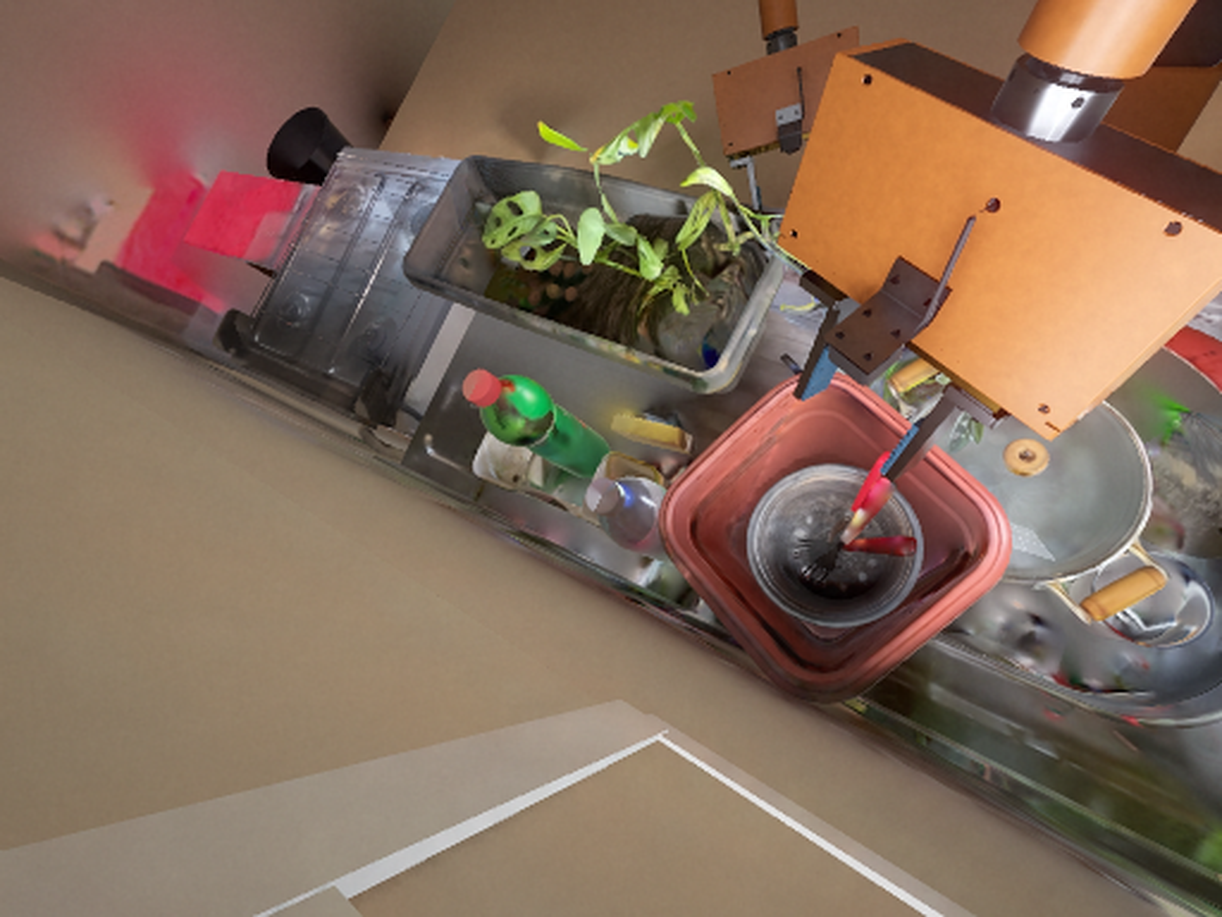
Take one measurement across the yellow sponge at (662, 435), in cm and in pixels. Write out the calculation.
Actual span ≈ 10.9 cm
Endpoints: (611, 423), (695, 444)
Apparent span = √((695 − 611)² + (444 − 423)²) = 87 px
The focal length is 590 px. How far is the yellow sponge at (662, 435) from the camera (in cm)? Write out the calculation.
Depth = focal length × actual span ÷ apparent span = 590 × 10.9 ÷ 87 = 73.9 cm
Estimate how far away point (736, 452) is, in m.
0.54
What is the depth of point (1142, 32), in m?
0.17
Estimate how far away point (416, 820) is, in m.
0.12
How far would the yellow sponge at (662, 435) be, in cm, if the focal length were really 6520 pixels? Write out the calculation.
Depth = focal length × actual span ÷ apparent span = 6520 × 10.9 ÷ 87 = 816.9 cm
